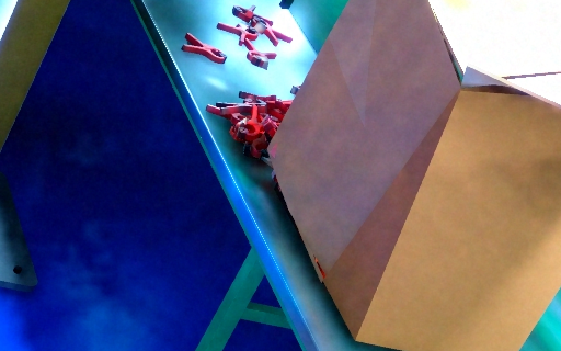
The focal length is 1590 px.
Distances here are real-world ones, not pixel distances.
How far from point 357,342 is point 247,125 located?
1.755 feet

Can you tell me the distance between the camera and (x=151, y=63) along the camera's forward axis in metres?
4.649

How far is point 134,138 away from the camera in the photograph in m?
4.175

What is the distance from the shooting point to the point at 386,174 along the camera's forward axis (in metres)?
2.330

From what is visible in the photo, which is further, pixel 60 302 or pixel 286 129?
pixel 60 302

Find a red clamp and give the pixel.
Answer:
(217,58)

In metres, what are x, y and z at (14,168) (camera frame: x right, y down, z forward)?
(-0.622, -0.017, 3.752)

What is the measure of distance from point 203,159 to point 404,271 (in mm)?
2013

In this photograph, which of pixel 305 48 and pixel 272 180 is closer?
pixel 272 180

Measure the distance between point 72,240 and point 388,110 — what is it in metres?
1.417

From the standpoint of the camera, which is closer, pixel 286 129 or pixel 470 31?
pixel 470 31

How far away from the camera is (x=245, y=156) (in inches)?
107.64

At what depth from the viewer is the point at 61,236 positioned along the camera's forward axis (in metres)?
3.590

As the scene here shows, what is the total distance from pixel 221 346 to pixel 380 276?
1152 mm

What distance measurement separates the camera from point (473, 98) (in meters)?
2.154

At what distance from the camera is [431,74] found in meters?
2.245

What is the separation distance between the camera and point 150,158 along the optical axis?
13.525ft

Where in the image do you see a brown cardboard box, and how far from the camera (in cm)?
[439,265], 230.9 cm

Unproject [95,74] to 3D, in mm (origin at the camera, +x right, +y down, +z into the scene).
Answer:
(-509, -280, 4406)
